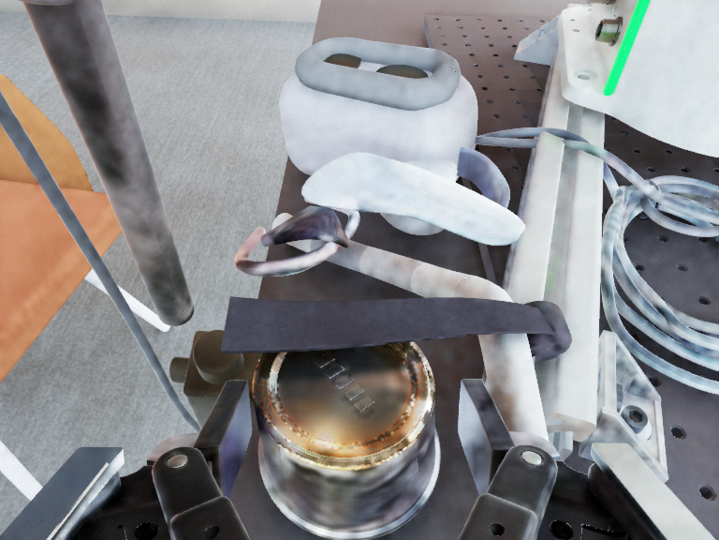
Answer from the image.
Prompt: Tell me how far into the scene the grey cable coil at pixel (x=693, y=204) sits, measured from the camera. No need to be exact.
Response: Roughly 0.28 metres

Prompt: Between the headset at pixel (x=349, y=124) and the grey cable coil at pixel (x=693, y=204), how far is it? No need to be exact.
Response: Roughly 0.21 metres

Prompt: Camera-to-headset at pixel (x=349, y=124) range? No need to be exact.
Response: Roughly 0.29 metres

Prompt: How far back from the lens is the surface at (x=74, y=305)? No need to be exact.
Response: Roughly 1.31 metres

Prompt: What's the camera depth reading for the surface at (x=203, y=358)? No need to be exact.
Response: Roughly 0.22 metres

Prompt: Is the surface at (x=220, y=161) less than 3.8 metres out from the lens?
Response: Yes

